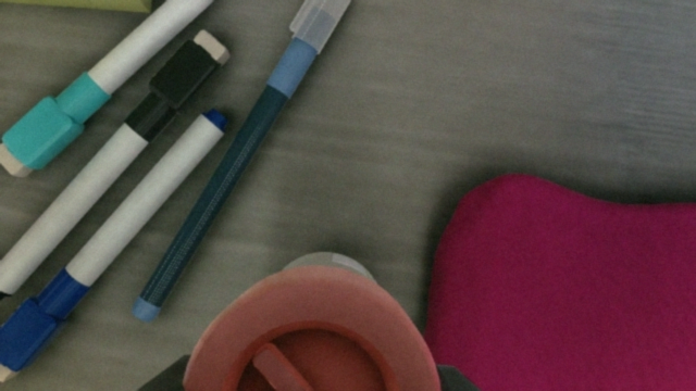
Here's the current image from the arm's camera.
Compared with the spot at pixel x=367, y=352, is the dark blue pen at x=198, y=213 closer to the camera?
no
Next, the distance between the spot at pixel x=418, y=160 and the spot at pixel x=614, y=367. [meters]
About 0.089 meters apart.
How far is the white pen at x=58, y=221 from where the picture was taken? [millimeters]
Estimated at 227 millimeters.
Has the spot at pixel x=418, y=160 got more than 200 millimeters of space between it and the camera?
yes
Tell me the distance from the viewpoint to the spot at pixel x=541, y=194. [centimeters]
Approximately 21.4 centimeters.
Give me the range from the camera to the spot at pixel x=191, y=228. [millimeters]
I'd estimate 228 millimeters.
